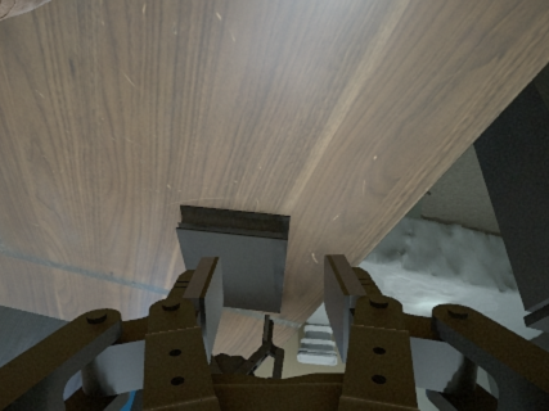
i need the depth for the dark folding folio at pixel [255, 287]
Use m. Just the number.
0.521

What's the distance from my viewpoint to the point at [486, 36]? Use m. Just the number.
0.281

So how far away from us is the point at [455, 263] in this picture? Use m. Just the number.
1.599

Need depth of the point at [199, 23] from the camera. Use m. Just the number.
0.291

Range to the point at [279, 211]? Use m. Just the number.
0.443

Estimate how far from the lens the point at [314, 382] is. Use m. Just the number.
0.084

